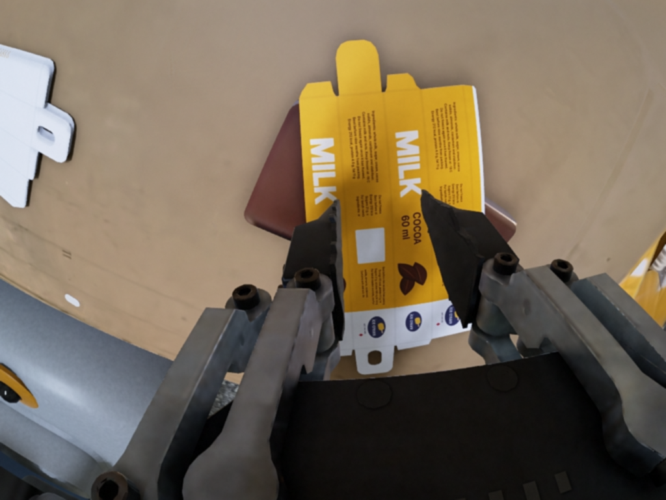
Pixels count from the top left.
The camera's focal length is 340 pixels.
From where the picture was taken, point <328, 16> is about 151 mm away.
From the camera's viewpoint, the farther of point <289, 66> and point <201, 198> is point <201, 198>.
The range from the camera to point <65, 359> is 303 mm.
